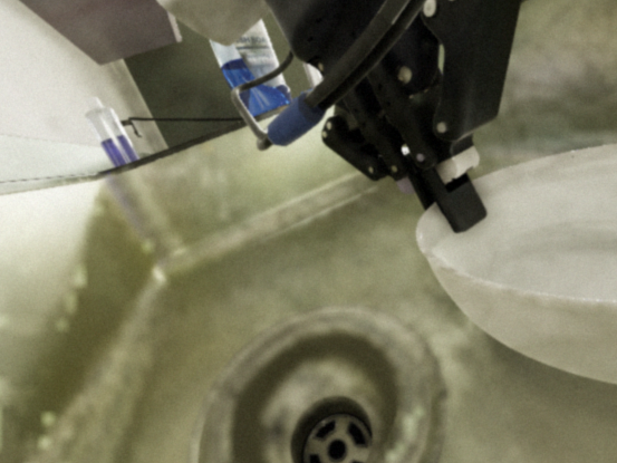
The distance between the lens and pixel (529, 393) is 4.1 inches.
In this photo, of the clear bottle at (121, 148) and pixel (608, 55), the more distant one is the clear bottle at (121, 148).
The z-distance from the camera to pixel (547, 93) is 9.2 inches.
